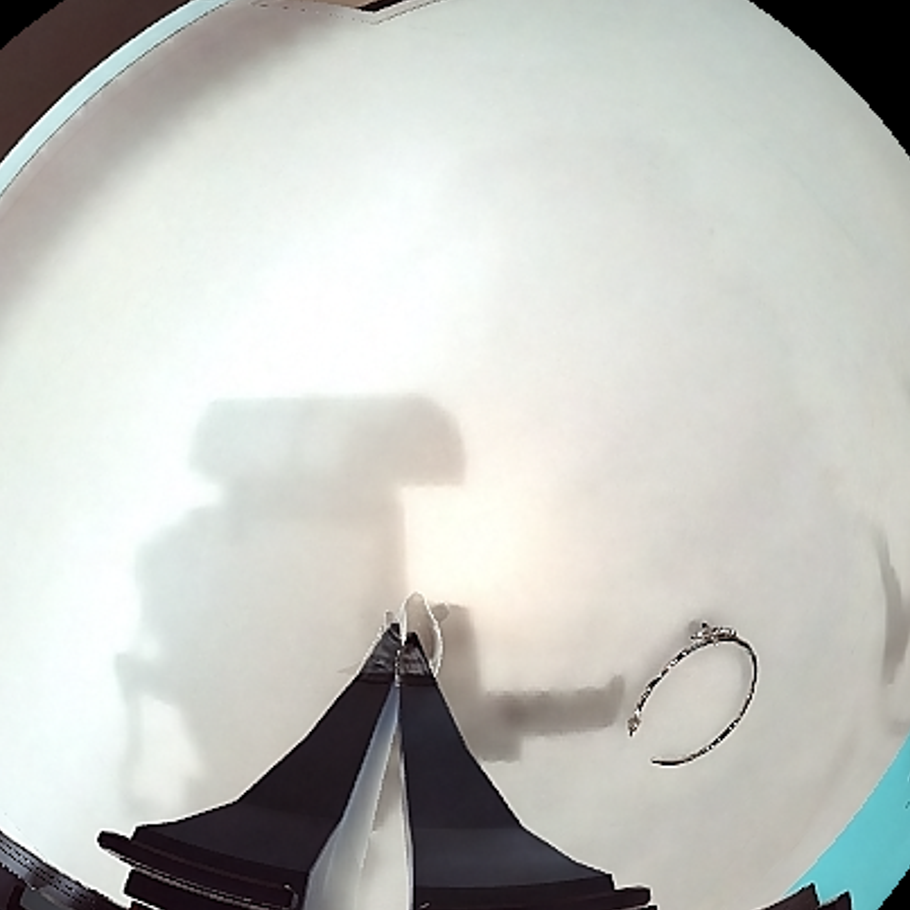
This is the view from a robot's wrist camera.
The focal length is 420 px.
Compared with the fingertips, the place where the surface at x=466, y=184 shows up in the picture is higher.
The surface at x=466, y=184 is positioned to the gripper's right.
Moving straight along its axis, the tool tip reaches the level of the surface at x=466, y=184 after 8.5 cm.
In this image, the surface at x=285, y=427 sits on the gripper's left.
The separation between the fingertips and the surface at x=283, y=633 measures 4.0 cm.
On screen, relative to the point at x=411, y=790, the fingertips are higher.
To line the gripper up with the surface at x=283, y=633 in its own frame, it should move 3.7 cm to the left and 1.1 cm down.
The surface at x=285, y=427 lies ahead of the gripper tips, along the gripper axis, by 4.0 cm.
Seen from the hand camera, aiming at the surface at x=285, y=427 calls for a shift up.
